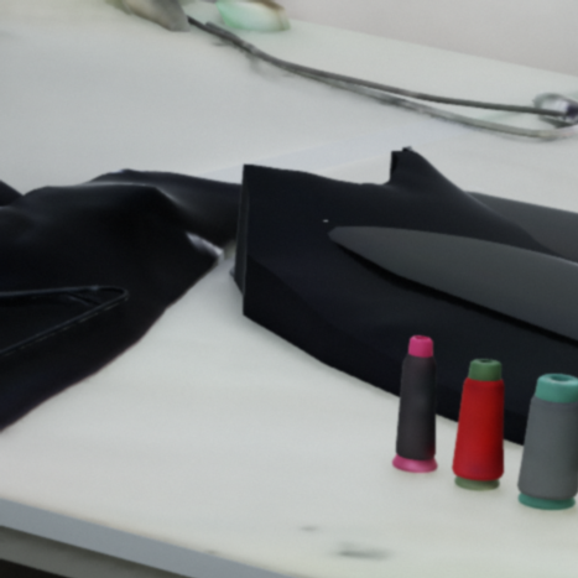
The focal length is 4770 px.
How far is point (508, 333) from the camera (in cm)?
450.5
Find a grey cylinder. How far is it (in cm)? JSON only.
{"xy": [550, 420], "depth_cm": 410.1}
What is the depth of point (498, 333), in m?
4.50
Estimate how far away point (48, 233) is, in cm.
466.4
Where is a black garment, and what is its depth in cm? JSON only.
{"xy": [499, 276], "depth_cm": 463.5}
